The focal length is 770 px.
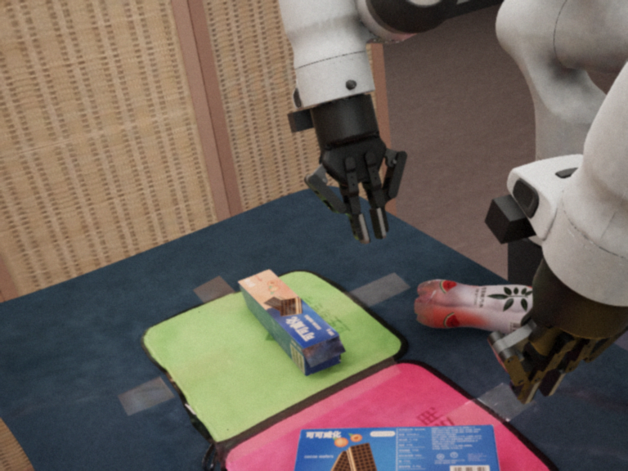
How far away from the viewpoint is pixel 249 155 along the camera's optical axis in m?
1.758

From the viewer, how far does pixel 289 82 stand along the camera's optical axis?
175.7 cm

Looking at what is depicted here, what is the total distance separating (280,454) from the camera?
0.910m

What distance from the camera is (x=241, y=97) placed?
1.695 metres

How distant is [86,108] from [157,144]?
0.545 feet

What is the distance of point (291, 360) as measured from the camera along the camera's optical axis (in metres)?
1.063

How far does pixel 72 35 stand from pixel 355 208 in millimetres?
841

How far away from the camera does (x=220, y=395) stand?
1017 millimetres

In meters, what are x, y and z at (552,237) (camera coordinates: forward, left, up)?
(0.526, -0.163, -0.001)

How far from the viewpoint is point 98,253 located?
5.577 feet

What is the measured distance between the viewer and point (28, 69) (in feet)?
4.851

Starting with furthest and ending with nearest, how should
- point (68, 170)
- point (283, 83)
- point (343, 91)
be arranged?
point (283, 83) > point (68, 170) > point (343, 91)

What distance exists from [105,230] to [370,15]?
1003mm

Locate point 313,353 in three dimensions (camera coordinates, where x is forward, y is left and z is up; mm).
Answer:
(1008, 1, -155)

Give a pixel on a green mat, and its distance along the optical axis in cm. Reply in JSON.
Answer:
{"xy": [199, 352], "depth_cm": 110.5}

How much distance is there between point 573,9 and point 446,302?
17.22 inches

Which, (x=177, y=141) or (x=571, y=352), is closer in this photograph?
(x=571, y=352)

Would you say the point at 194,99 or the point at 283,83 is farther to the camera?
the point at 283,83
